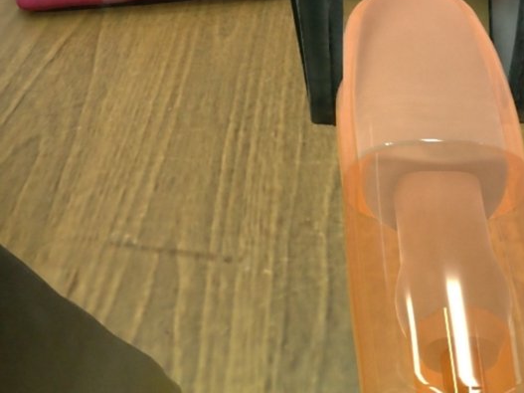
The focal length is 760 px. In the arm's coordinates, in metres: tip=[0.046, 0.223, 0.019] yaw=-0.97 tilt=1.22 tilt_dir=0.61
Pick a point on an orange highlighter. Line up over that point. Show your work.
Orange highlighter: at (412, 67)
Where the gripper would land: below the image
Offset right in the image ≈ 0.005 m
Offset up in the image ≈ 0.049 m
Image right, in the arm's axes = (cos(yaw), sin(yaw)) = (cos(-0.97), sin(-0.97)) = (0.565, -0.825)
Image up, in the arm's axes = (-sin(yaw), cos(yaw)) = (0.825, 0.565)
Move = offset right × image right + offset up × image up = 0.005 × (0.565, -0.825) + 0.049 × (0.825, 0.565) = (0.043, 0.024) m
Target = tip + move = (0.046, 0.223) + (0.043, 0.024) = (0.089, 0.247) m
Length of the move = √(0.043² + 0.024²) = 0.049 m
Lined up to begin with (within 0.02 m)? 0.049 ≥ 0.02, so no
